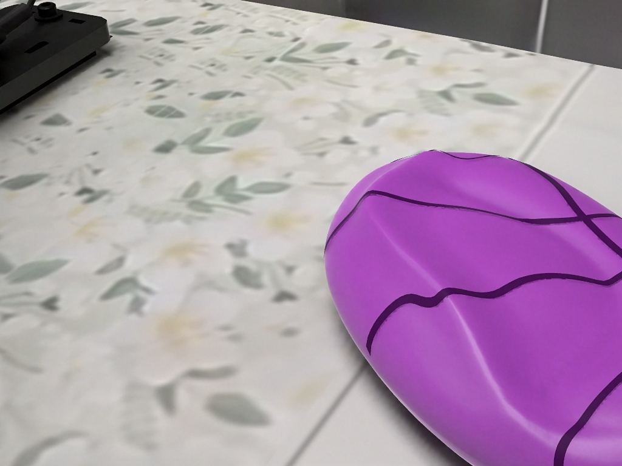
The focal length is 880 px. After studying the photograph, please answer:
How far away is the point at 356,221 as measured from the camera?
10.60 inches

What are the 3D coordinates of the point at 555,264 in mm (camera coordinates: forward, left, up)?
(254, -71, -9)

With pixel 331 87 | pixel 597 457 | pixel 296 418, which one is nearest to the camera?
pixel 597 457

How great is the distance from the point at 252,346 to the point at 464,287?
0.078 meters

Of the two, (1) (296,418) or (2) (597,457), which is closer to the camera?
(2) (597,457)

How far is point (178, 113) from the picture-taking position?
416 mm

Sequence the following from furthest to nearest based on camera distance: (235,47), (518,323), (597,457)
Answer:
(235,47) > (518,323) > (597,457)

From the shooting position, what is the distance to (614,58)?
0.445m

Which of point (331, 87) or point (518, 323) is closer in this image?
point (518, 323)

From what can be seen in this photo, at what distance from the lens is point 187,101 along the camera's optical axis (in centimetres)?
42.5

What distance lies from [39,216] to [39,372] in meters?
0.091

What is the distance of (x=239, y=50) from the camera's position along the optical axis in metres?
0.471

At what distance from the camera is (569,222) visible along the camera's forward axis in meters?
0.275

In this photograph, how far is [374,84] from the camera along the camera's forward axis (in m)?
0.432

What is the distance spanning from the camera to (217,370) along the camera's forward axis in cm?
27.5

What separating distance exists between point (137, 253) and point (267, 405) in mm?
94

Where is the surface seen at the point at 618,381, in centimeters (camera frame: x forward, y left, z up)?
(21.7, -7.6, -3.7)

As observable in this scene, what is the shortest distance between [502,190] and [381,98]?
0.140 m

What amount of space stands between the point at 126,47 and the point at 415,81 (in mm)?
163

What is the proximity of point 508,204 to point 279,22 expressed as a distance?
25.4cm

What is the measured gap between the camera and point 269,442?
25.1 centimetres

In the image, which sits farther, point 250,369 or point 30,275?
point 30,275

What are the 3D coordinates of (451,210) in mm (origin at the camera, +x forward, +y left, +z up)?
(279, -45, 7)
